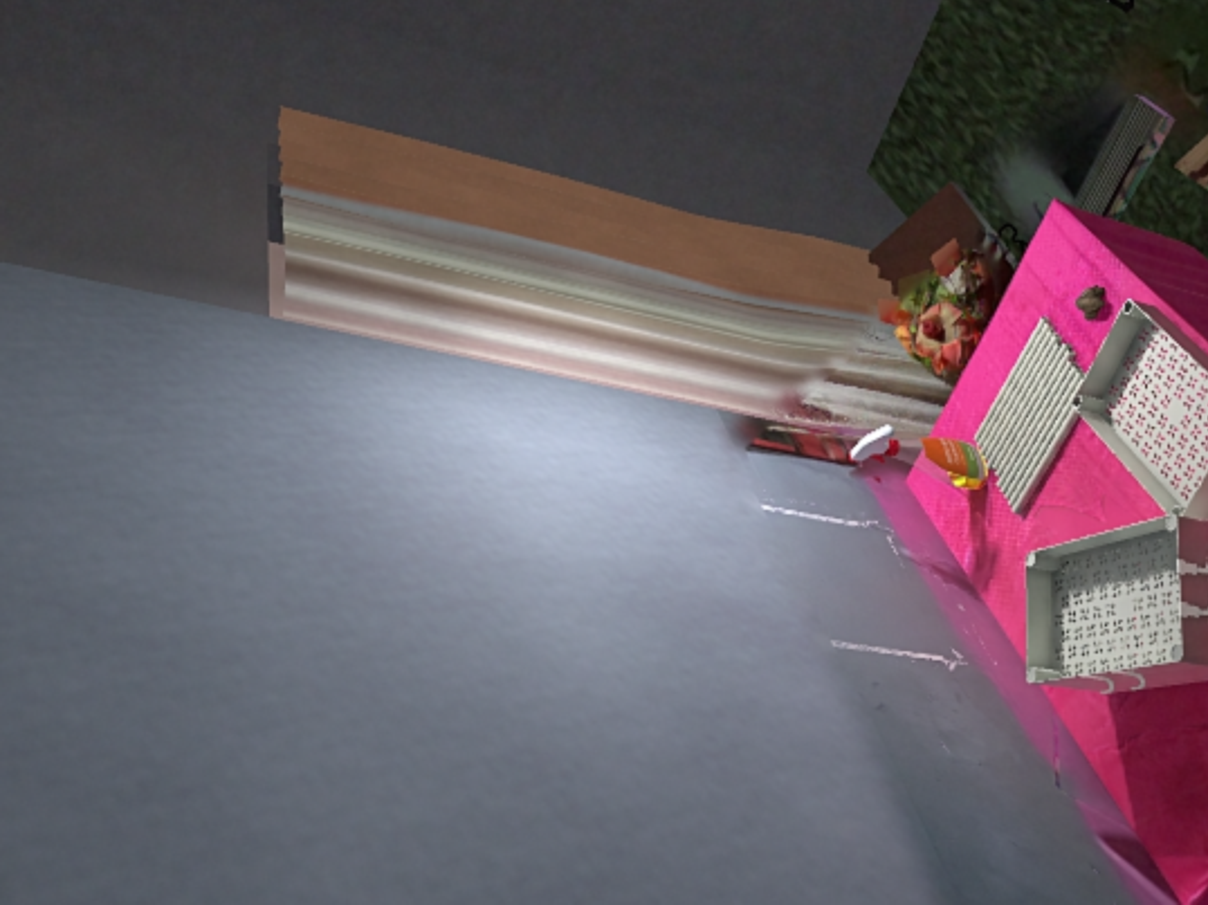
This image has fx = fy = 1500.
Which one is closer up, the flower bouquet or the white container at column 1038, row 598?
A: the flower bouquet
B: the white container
B
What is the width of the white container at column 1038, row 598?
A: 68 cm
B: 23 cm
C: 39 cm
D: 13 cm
B
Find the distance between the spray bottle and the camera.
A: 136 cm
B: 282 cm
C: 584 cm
B
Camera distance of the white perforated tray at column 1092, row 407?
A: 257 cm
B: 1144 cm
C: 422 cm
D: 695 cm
A
